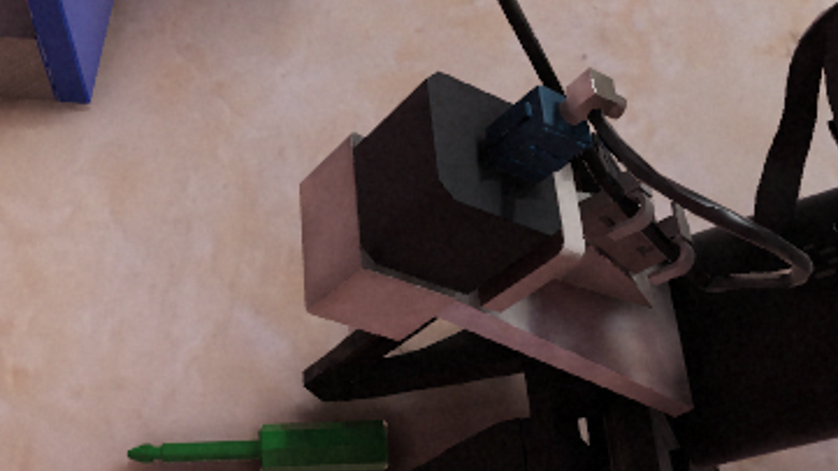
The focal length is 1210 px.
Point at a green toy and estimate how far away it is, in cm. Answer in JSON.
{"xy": [358, 455], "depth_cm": 35.6}
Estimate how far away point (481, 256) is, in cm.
23.1
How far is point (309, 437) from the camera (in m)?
0.36
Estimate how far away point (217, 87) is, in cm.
43.5
